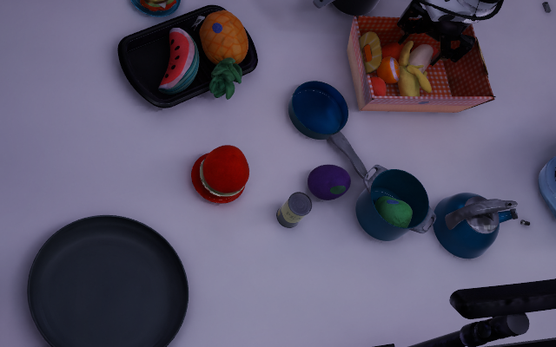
The camera's distance to the teal pot @ (400, 190) comes out to 1.6 m.
The camera's distance to the small pan @ (322, 102) comes out to 1.6 m.
The camera's distance to the pineapple toy @ (224, 28) comes out to 1.5 m.
The camera's distance to the dark grey plate @ (120, 293) comes out to 1.3 m.
